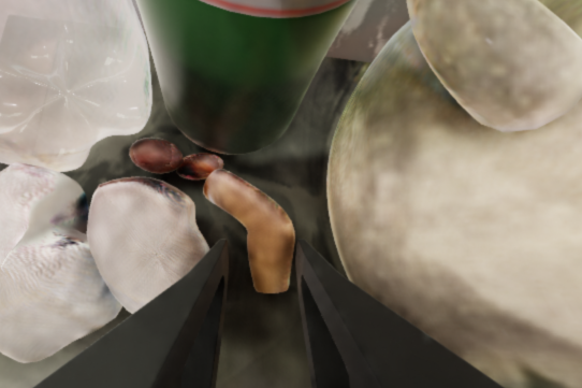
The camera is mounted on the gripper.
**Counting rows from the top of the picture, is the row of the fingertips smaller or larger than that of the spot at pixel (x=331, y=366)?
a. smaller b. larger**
a.

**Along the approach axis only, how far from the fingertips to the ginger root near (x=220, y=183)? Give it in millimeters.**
17 millimeters

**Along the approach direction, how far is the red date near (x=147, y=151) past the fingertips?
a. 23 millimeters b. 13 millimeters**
a.

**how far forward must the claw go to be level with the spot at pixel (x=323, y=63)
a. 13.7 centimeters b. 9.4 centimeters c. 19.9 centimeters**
b.

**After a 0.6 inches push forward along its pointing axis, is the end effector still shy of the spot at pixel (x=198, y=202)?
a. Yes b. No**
a.

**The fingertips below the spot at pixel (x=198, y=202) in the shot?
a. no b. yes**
b.

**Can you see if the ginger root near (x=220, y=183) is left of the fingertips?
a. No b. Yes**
b.

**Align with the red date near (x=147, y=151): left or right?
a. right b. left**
b.

